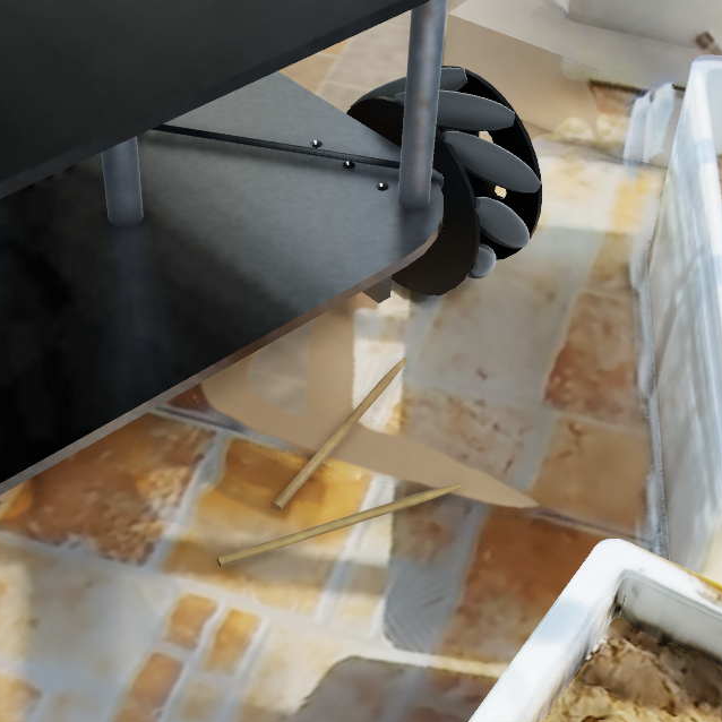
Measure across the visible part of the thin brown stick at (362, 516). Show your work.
Real size ≈ 16.7 cm
Edge pixels: (218, 562), (460, 485)
Apparent size = sqrt((460 - 218)^2 + (562 - 485)^2) = 254 px
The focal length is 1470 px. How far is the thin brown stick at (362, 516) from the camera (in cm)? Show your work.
Distance = focal length * real size / apparent size = 1470 * 16.7 / 254 = 96.6 cm
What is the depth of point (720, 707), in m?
0.74
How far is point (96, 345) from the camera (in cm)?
84.3
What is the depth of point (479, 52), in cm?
122.4
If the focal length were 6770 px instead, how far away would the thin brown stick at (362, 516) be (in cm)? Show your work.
Distance = focal length * real size / apparent size = 6770 * 16.7 / 254 = 445.1 cm
